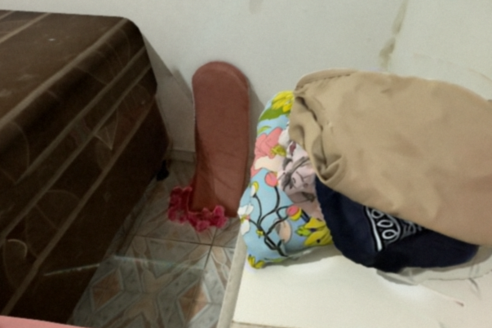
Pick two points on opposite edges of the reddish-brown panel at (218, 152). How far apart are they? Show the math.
Actual size ≈ 63.0 cm
Edge pixels: (217, 205), (221, 61)
Apparent size = sqrt((221 - 217)^2 + (205 - 61)^2) = 144 px
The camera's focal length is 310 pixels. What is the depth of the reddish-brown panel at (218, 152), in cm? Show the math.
Distance from the camera = focal length * actual size / apparent size = 310 * 63.0 / 144 = 135.6 cm
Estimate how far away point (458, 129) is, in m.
0.30
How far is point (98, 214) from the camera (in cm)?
103.0
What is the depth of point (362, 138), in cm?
26.6
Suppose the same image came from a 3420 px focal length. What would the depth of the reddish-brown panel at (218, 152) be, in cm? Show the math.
Distance from the camera = focal length * actual size / apparent size = 3420 * 63.0 / 144 = 1496.2 cm
